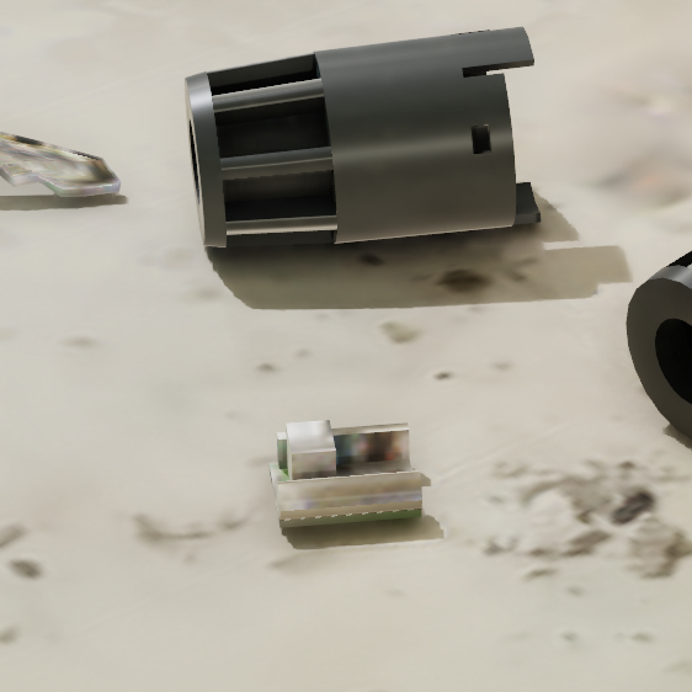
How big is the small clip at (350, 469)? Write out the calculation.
Actual size ~ 1.6 cm
Edges: (271, 476), (411, 465)
Size in pixels = sqrt((411 - 271)**2 + (476 - 465)**2) = 140 px
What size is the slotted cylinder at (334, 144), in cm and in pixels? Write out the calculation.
Actual size ~ 3.9 cm
Edges: (191, 160), (511, 126)
Size in pixels = sqrt((511 - 191)**2 + (160 - 126)**2) = 322 px
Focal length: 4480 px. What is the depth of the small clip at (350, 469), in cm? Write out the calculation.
Depth = focal length * actual size / size in pixels = 4480 * 1.6 / 140 = 51.2 cm
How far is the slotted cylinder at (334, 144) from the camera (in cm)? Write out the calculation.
Depth = focal length * actual size / size in pixels = 4480 * 3.9 / 322 = 54.3 cm
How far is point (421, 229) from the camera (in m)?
0.555
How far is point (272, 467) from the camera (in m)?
0.512
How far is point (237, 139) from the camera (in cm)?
54.8
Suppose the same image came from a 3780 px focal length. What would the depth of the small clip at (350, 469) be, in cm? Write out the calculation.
Depth = focal length * actual size / size in pixels = 3780 * 1.6 / 140 = 43.2 cm
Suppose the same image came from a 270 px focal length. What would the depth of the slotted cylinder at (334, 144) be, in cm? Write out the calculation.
Depth = focal length * actual size / size in pixels = 270 * 3.9 / 322 = 3.3 cm
